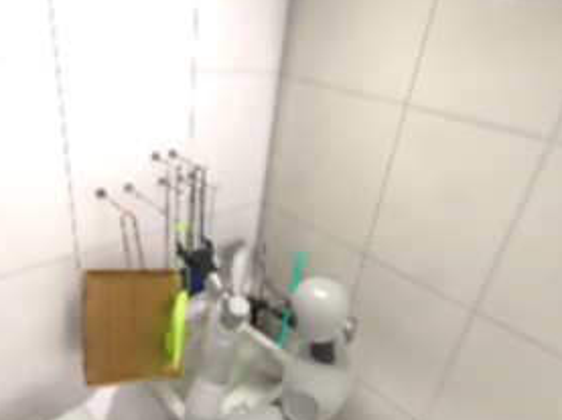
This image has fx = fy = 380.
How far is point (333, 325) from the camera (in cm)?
111.5
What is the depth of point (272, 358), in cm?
182.0
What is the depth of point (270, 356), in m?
1.828
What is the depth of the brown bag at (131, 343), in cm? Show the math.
True size ≈ 39.3 cm
Edge pixels: (123, 270), (136, 383)
Size in pixels = sqrt((136 - 123)^2 + (383 - 270)^2) = 114 px
Depth = focal length * true size / size in pixels = 380 * 39.3 / 114 = 131.0 cm
